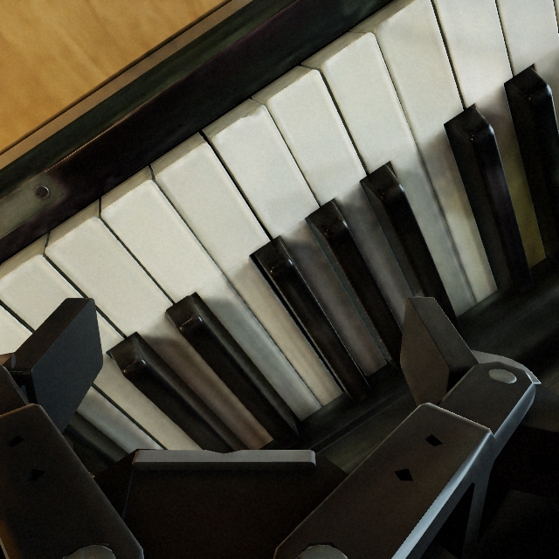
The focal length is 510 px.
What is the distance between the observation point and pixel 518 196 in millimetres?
234

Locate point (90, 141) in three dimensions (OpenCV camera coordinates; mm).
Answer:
(-70, -51, 187)

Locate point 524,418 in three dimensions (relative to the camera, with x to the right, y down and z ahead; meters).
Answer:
(0.045, 0.026, 0.093)

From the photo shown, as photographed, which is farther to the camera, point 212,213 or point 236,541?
point 212,213

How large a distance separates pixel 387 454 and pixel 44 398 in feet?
0.248

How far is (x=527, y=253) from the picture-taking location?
0.253 meters

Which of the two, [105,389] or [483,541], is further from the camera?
[105,389]

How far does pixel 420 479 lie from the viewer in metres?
0.066

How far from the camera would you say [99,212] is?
185 mm

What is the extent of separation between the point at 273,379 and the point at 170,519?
6.74 inches

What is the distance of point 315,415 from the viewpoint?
10.05 inches

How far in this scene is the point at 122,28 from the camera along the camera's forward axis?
2.653ft

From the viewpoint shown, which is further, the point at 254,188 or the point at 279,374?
the point at 279,374

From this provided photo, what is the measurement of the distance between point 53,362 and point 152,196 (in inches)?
3.31

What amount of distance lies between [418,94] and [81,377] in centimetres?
15.7

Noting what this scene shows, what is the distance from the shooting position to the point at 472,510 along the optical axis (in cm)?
7.7

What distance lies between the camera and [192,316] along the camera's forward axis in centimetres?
20.0
